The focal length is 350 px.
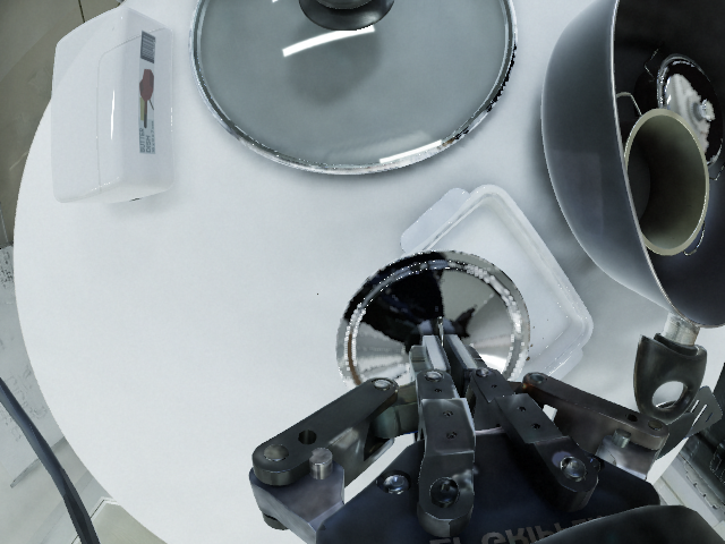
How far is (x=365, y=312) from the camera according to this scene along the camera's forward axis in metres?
0.16

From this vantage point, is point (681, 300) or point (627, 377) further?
point (627, 377)

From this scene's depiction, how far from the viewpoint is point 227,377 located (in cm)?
27.5

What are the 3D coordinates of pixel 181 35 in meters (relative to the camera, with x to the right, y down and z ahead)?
(-0.146, -0.191, 0.206)

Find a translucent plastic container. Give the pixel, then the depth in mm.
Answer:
[117,124], 166 mm

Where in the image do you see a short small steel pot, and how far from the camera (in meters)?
(645, 85), 0.185 meters

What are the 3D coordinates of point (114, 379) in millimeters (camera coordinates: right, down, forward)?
(-257, 111, 283)

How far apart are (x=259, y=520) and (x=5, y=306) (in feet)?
4.96

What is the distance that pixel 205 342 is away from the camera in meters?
0.27

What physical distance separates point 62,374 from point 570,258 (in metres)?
0.54

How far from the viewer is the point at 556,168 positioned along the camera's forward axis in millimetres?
188

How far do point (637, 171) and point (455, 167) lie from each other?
16.5 centimetres

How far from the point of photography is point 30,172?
23.3cm

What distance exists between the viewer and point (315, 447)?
8.0 cm

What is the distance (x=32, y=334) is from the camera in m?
0.28

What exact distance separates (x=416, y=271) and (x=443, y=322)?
0.03 m

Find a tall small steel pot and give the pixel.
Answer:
[679, 159]

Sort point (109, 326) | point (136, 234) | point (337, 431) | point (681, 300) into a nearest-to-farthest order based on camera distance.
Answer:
point (337, 431) → point (681, 300) → point (136, 234) → point (109, 326)

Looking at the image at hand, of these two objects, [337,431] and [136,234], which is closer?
[337,431]

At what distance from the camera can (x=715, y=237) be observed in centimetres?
20.2
